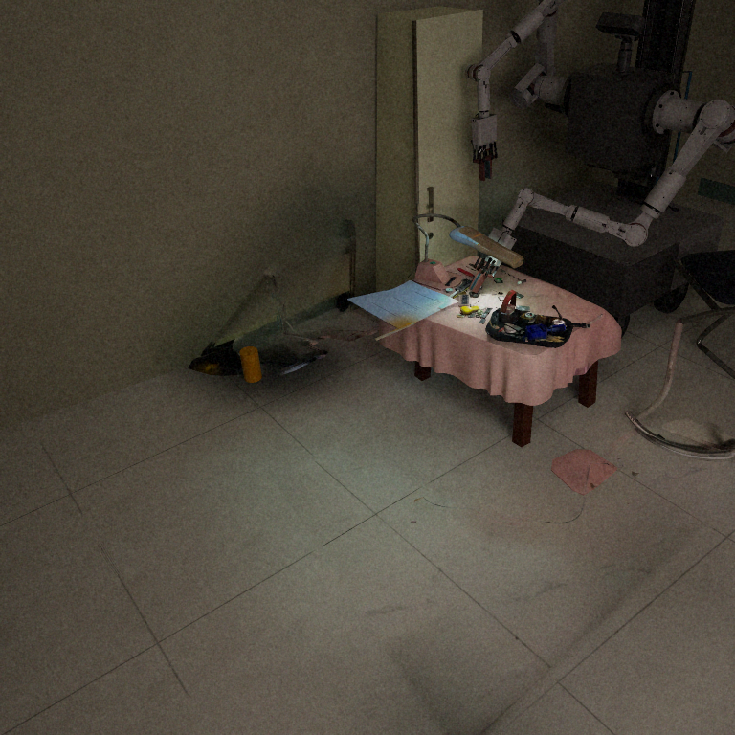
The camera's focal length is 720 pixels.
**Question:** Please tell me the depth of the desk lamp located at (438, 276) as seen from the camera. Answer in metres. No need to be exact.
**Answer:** 2.4

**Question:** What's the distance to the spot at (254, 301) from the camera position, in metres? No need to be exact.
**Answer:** 2.7

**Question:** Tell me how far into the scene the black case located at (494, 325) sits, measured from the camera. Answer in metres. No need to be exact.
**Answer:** 2.1

